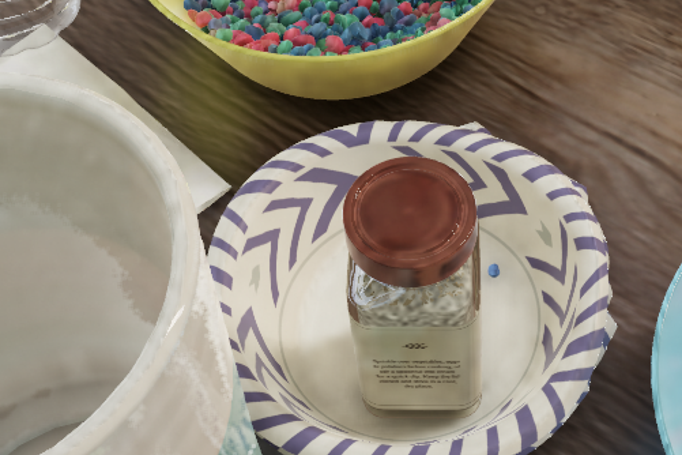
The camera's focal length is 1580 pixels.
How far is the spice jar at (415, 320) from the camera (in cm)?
52.7
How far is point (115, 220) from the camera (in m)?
0.47
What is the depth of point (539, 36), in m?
0.69
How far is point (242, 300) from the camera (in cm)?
57.3
